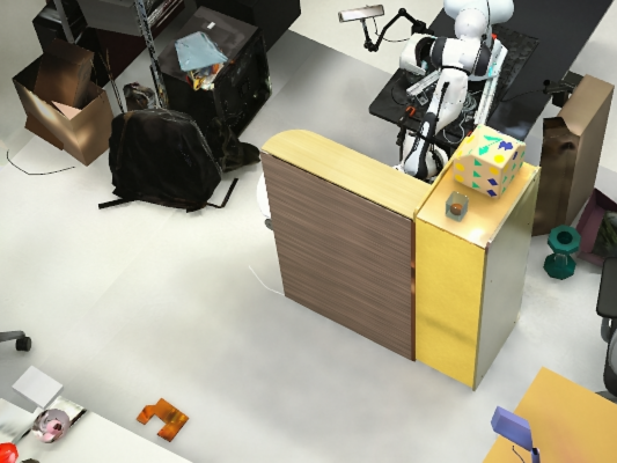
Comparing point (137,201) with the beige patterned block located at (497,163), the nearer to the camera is the beige patterned block located at (497,163).
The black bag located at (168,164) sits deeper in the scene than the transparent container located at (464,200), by 1.19 m.
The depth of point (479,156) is 3.90 m.
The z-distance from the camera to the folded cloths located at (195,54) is 5.13 m.
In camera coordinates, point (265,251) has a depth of 5.19 m.
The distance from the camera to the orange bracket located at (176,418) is 4.75 m.
